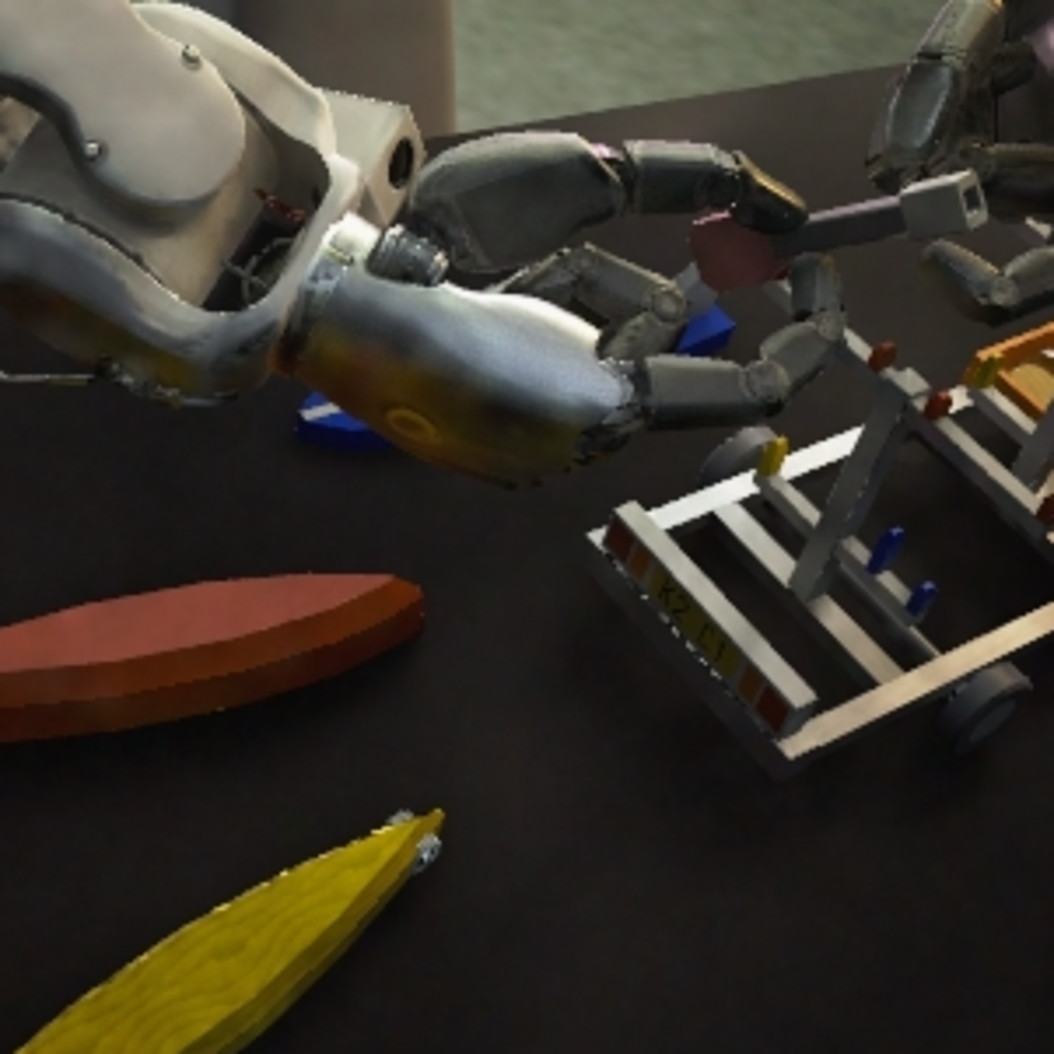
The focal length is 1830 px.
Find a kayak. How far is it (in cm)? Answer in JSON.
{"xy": [201, 1020], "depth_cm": 61.8}
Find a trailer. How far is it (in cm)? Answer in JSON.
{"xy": [831, 551], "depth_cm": 75.0}
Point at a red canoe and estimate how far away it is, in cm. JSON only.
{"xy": [47, 656], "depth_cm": 70.4}
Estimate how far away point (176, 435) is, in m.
0.847
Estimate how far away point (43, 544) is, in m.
0.792
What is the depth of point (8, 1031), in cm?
63.8
